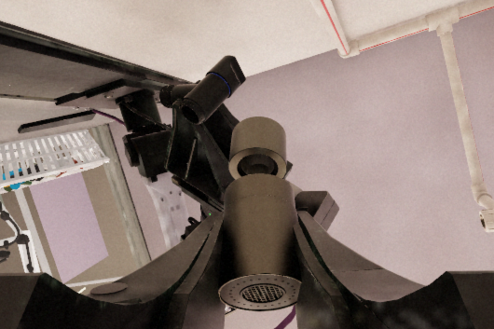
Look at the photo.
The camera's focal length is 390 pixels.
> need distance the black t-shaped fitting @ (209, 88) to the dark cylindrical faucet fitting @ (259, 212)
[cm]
Estimated: 19.8 cm.
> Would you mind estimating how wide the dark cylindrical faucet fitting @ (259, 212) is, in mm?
Somewhere near 26 mm.
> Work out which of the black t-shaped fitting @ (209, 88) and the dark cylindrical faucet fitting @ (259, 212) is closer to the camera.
The dark cylindrical faucet fitting is closer.
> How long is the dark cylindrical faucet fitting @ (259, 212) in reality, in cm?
close to 7.5 cm
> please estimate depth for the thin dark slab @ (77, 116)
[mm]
Somewhere near 741 mm.
